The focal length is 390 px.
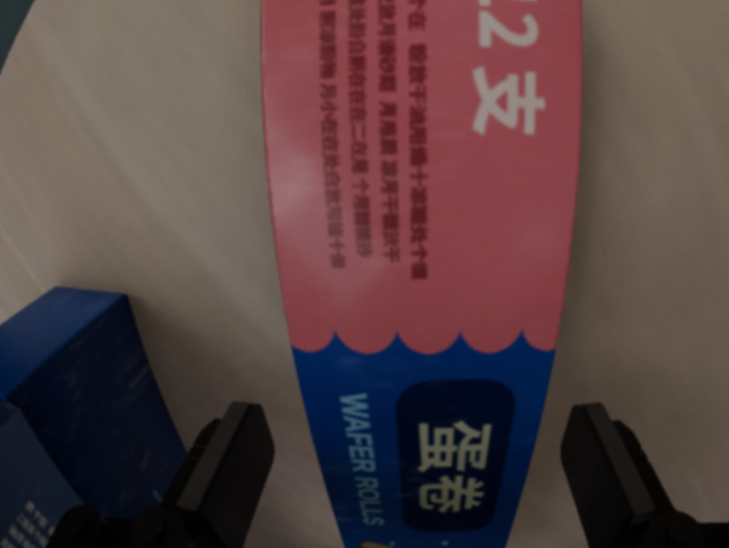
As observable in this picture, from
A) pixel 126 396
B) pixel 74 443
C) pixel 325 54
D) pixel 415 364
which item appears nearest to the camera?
pixel 325 54

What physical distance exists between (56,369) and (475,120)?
132mm

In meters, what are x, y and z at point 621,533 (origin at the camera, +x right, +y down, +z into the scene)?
(0.048, 0.053, 0.055)

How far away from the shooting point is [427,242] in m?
0.067

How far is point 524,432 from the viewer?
0.081 metres

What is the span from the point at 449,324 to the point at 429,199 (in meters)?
0.024

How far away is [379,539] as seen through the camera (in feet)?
0.351

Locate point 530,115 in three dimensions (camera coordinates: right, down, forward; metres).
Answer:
(0.026, -0.026, 0.056)

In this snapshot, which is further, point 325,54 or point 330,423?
point 330,423

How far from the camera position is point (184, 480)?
0.076 m

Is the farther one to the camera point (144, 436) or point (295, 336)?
point (144, 436)

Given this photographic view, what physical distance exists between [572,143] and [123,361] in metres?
0.155

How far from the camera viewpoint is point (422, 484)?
0.092 m

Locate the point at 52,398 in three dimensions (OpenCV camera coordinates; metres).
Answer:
(-0.097, 0.038, 0.092)

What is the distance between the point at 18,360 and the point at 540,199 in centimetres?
14.8

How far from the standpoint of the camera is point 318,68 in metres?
0.058

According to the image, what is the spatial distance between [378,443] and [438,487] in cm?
2.3

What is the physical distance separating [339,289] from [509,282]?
0.102 feet

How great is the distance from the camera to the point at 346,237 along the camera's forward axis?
69 mm

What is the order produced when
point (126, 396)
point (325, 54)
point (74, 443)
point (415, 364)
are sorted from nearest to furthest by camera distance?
point (325, 54), point (415, 364), point (74, 443), point (126, 396)

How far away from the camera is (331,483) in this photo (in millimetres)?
97

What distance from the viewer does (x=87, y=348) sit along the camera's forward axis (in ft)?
0.361

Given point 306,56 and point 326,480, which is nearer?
point 306,56
